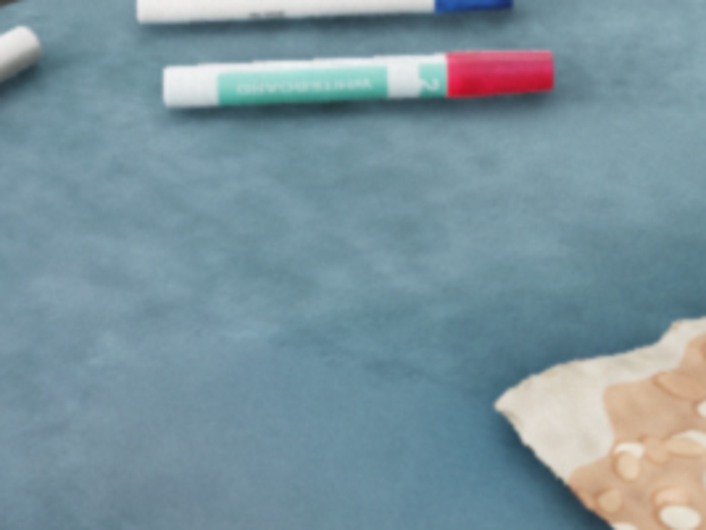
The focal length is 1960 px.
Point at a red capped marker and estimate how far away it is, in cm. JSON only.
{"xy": [317, 80], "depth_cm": 70.1}
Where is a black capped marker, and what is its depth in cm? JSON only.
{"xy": [25, 46], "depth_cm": 72.0}
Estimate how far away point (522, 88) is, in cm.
70.6
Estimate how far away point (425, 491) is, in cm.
56.1
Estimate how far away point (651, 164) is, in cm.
68.1
